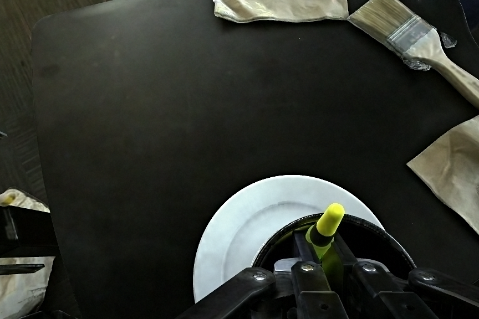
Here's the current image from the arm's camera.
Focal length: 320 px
Query: gap between jaw tips and the paint brush at (417,36) (centimeters)?
Result: 31.0 centimeters
